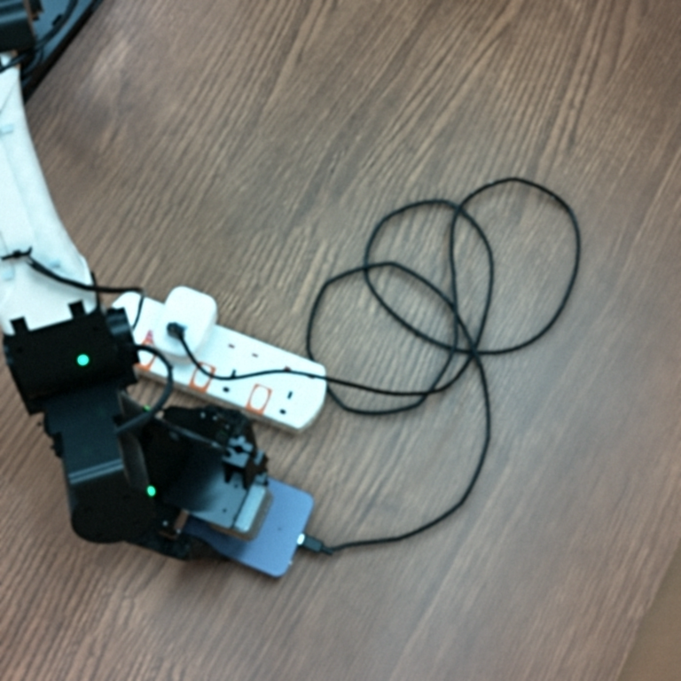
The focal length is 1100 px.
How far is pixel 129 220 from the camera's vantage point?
1.031 metres

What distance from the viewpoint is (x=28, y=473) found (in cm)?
95.3

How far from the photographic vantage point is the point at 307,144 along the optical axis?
1068 mm

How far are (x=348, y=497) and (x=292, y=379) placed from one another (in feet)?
0.375

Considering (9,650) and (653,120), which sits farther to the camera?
(653,120)

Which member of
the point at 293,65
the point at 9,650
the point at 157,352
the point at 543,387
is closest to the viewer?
the point at 157,352

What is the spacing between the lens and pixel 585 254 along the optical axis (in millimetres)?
1053

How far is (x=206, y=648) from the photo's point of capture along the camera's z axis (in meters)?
0.918

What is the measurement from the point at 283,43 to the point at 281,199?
17.2 cm

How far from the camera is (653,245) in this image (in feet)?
3.480

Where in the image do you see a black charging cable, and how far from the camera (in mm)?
(453, 349), 991 mm

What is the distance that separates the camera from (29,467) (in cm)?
95.4

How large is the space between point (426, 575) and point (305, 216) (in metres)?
0.351

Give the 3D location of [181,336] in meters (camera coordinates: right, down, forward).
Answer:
(-0.132, -0.003, 0.909)

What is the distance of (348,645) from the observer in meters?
0.927

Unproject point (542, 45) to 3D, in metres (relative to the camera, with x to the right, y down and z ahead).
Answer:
(0.206, -0.301, 1.121)

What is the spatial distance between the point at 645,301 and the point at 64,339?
1.860 ft

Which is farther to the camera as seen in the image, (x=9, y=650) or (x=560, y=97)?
(x=560, y=97)
